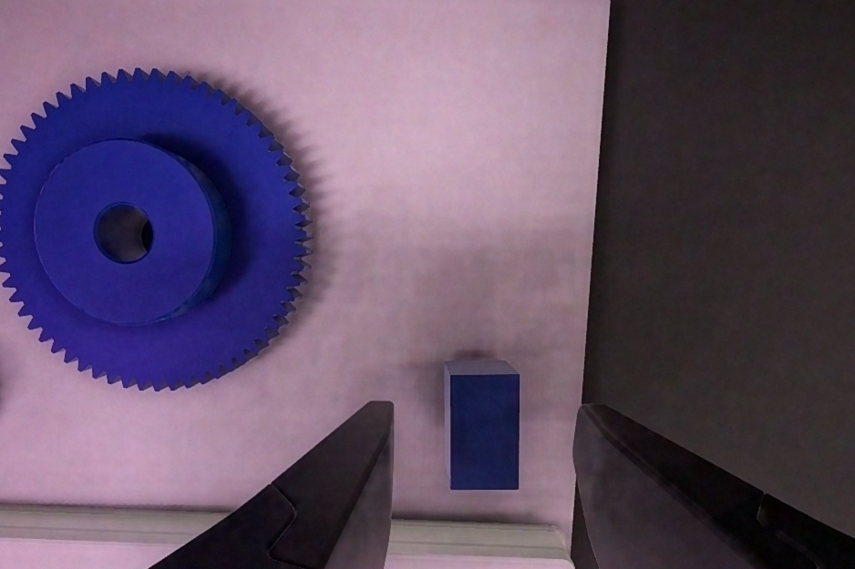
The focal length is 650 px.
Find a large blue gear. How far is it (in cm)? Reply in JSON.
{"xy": [97, 208], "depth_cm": 11.7}
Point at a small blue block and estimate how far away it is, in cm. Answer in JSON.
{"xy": [489, 431], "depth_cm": 11.5}
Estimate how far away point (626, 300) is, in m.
0.14
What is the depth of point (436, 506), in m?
0.14
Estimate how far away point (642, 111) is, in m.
0.14
